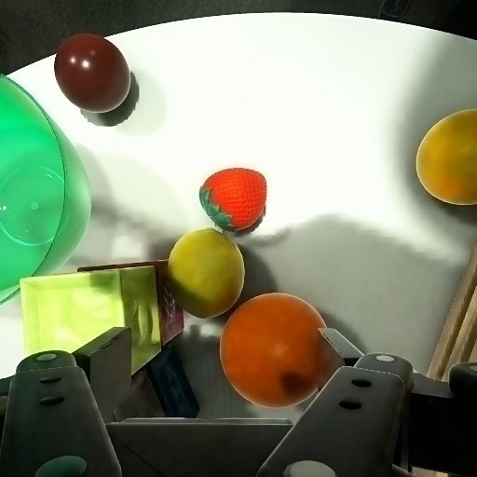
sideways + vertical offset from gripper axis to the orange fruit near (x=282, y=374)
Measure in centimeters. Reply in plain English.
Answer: Centering the claw on the orange fruit near (x=282, y=374) means moving it 3.0 cm right and 3.3 cm down.
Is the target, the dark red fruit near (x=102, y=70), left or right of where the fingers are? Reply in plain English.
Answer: Measured against the claw, the dark red fruit near (x=102, y=70) lies left.
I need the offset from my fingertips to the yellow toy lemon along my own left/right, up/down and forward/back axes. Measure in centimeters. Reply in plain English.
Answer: To touch the yellow toy lemon, the robot must shift its gripper 1.2 cm left, 1.2 cm up and 9.3 cm forward.
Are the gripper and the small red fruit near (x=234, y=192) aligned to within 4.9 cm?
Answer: No
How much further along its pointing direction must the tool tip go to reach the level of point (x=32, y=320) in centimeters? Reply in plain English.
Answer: Measured along the approach axis, the fingertips are short of point (x=32, y=320) by 4.9 cm.
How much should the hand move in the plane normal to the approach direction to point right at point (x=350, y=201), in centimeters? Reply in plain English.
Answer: The sideways and vertical offset from the gripper's axis to point (x=350, y=201) is 8.9 cm right and 7.1 cm up.
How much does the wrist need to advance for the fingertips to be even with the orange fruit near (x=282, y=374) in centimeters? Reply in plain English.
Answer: The approach-axis offset between the TCP and the orange fruit near (x=282, y=374) is 6.9 cm.
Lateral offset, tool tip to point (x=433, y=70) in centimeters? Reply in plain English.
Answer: Measured sideways from the fingers, the position of point (x=433, y=70) is 14.9 cm right.
